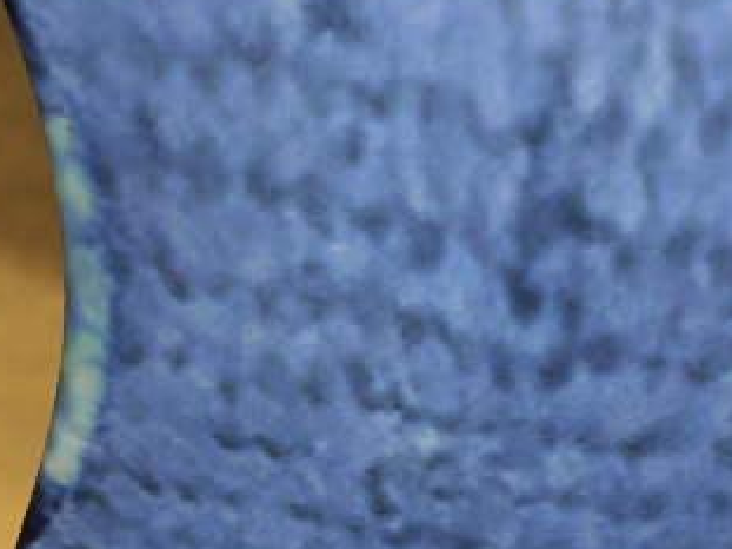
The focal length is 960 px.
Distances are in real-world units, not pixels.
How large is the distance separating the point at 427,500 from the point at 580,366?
1.8 centimetres

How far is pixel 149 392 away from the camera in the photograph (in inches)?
2.82

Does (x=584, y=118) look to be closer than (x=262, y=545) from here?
Yes

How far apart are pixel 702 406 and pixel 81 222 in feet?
0.144

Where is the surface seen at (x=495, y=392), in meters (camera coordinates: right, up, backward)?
(0.009, -0.008, -0.068)

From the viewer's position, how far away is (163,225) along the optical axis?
6.3 centimetres

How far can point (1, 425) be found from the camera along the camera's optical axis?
0.166m

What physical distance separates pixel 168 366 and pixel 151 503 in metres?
0.015

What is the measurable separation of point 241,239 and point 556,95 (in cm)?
2.2

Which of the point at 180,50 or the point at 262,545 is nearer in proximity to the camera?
the point at 180,50

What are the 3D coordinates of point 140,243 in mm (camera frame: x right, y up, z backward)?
(-15, 2, -64)

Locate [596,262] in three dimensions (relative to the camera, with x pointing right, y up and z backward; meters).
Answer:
(0.015, 0.001, -0.062)

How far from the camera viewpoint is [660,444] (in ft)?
0.225

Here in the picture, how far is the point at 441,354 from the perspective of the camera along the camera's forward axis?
6.7 centimetres

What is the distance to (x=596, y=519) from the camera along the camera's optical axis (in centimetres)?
7.3

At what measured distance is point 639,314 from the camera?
64 millimetres

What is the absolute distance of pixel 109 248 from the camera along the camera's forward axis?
0.064 meters

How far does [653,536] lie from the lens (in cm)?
7.4

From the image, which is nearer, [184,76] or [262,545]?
[184,76]
